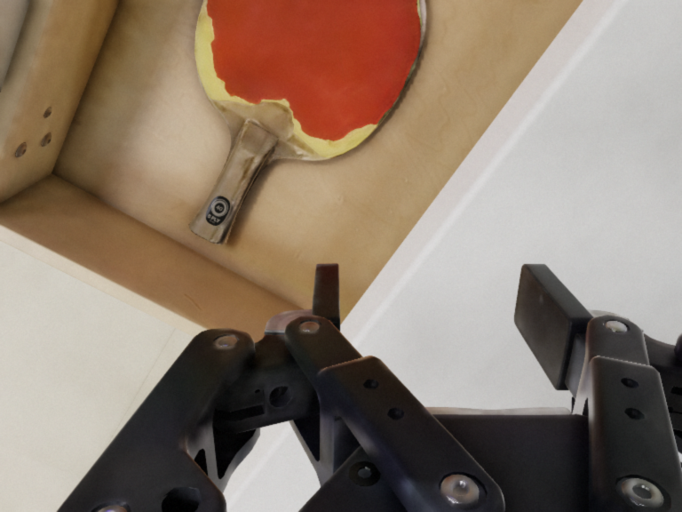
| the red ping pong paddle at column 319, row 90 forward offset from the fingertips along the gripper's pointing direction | 24 cm |
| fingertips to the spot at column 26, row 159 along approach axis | 21 cm |
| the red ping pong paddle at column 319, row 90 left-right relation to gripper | Left |
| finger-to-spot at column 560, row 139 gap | 12 cm |
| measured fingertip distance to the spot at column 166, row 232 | 33 cm |
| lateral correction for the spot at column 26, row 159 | Left: 24 cm |
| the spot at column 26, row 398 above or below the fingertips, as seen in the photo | Below |
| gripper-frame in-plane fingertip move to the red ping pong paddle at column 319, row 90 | Left: 4 cm, up: 4 cm |
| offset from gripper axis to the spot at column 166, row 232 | Left: 17 cm, down: 8 cm |
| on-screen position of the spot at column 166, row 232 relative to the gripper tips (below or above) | Above |
